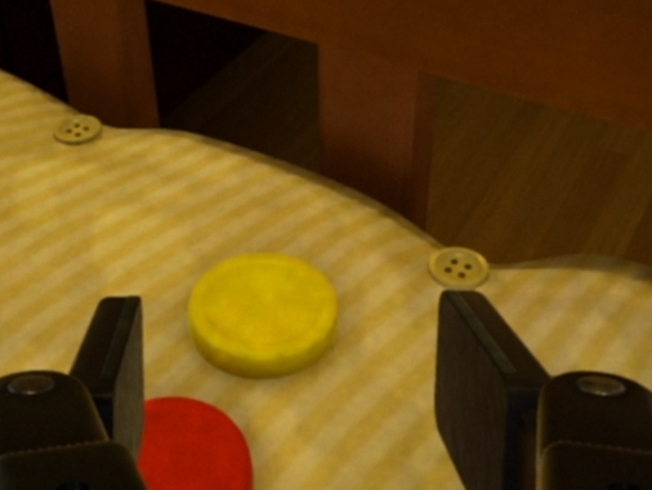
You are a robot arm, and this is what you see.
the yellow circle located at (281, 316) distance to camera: 8.1 inches
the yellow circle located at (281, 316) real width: 1.2 inches
